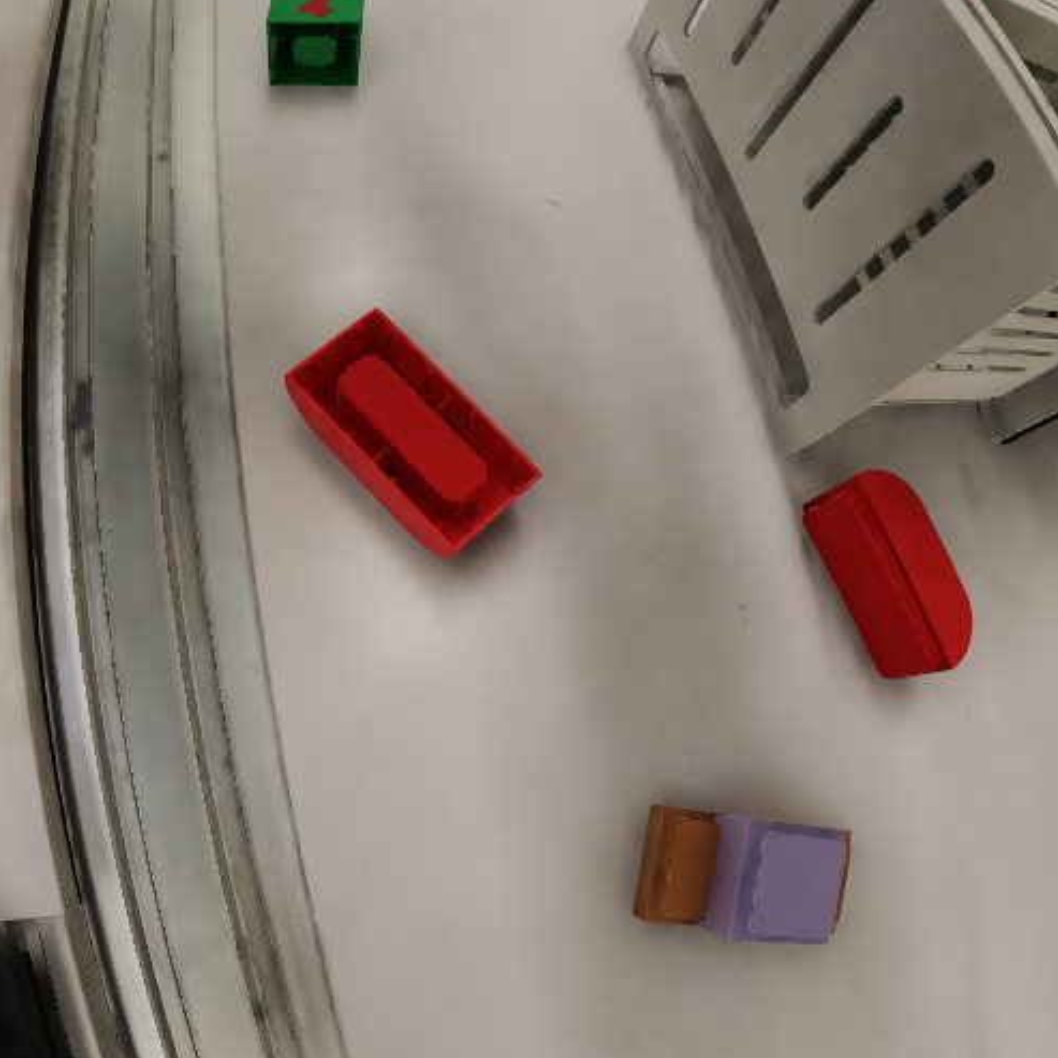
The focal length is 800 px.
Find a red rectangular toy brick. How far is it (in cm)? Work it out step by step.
Position in the image: (357, 402)
Endpoints: (358, 478), (456, 384)
Apparent size = sqrt((456 - 358)^2 + (478 - 384)^2) = 136 px
True size: about 3.5 cm
Depth = focal length * true size / apparent size = 800 * 3.5 / 136 = 20.6 cm
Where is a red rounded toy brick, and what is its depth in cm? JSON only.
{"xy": [863, 554], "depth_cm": 21.3}
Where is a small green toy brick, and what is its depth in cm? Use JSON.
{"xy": [303, 41], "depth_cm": 21.2}
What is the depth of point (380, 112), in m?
0.23
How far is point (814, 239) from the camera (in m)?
0.20
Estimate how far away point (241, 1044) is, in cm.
20.3
